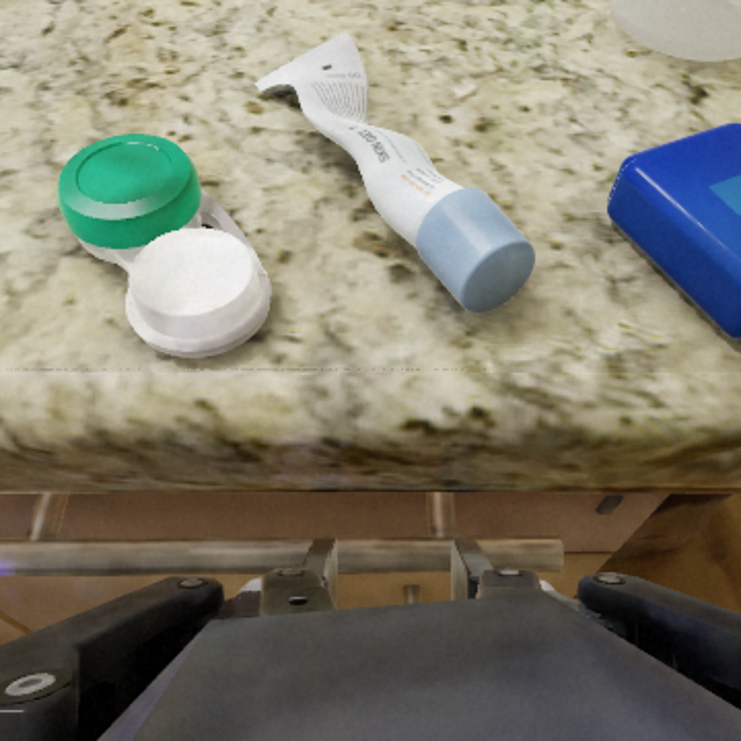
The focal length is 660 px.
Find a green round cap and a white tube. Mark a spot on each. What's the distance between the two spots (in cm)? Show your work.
Green round cap: at (106, 204), depth ≈ 14.8 cm
White tube: at (330, 64), depth ≈ 20.0 cm
Difference in the image plane ≈ 7.3 cm
Depth difference = 20.0 - 14.8 = 5.2 cm
Straight-line distance = √(difference in the image plane² + depth difference²) = √(7.3² + 5.2²) = 9.0 cm
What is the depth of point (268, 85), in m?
0.202
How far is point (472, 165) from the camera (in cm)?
18.5
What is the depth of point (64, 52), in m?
0.213
